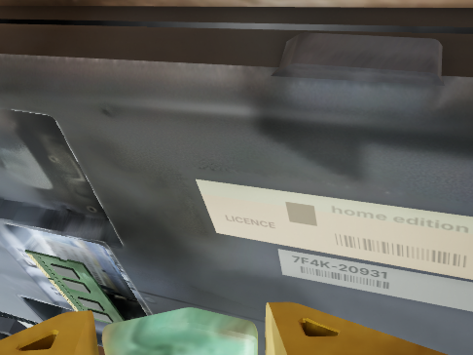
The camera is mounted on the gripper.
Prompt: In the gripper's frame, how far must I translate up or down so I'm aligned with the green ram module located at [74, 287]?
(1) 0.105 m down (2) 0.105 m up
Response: (1)

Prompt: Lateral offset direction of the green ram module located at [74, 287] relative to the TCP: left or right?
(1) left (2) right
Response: (1)

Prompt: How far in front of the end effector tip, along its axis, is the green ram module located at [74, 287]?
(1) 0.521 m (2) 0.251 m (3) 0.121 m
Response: (3)

